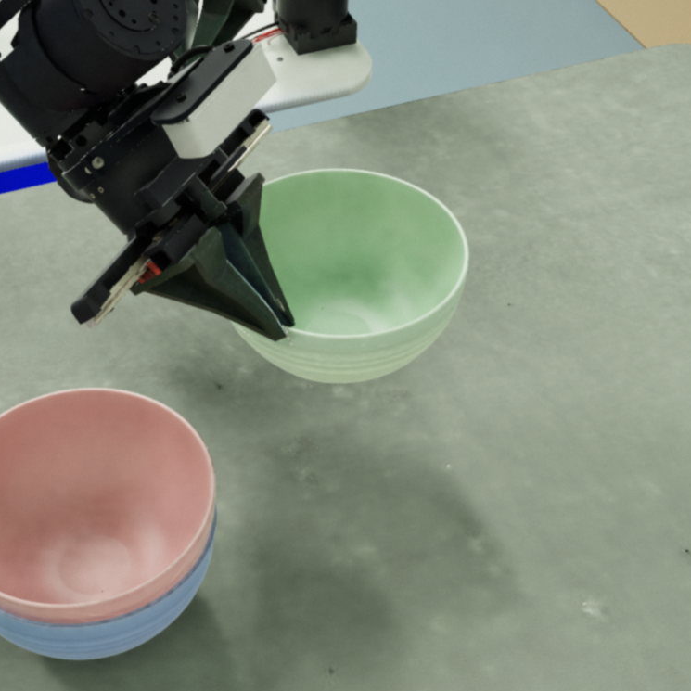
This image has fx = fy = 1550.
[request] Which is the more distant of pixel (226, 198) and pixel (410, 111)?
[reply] Pixel (410, 111) is more distant.
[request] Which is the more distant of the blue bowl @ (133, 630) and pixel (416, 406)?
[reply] Pixel (416, 406) is more distant.
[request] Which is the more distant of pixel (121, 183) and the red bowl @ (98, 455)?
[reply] The red bowl @ (98, 455) is more distant.
